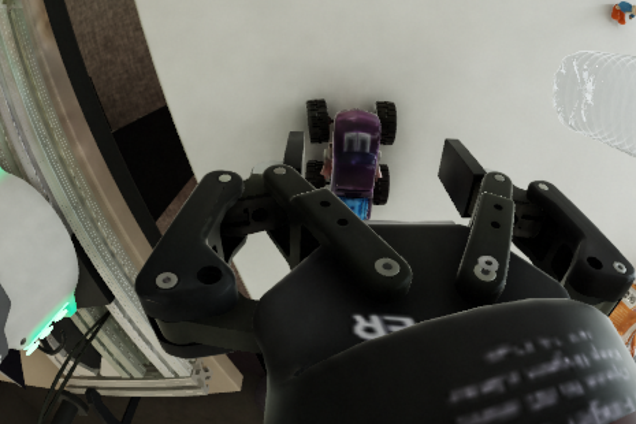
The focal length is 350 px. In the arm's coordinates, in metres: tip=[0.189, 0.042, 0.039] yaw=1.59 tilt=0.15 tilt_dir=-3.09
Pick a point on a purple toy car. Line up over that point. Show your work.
Purple toy car: pixel (346, 164)
Spot straight below the gripper: (369, 139)
Gap right in the picture ≈ -0.011 m
Gap up in the picture ≈ -0.014 m
Picture right, in the arm's axes = (cos(yaw), sin(yaw)) = (cos(1.59), sin(1.59)) = (-0.019, 1.000)
Picture up, in the arm's axes = (-sin(yaw), cos(yaw)) = (-1.000, -0.019)
Move = gap right × picture right + gap up × picture up = -0.011 × (-0.019, 1.000) + (-0.014) × (-1.000, -0.019) = (0.014, -0.011) m
Target = tip + move = (0.189, 0.042) + (0.014, -0.011) = (0.203, 0.031) m
Length of the move = √(0.014² + (-0.011)²) = 0.018 m
Lined up before the move (within 0.02 m)? 0.018 < 0.02, so yes
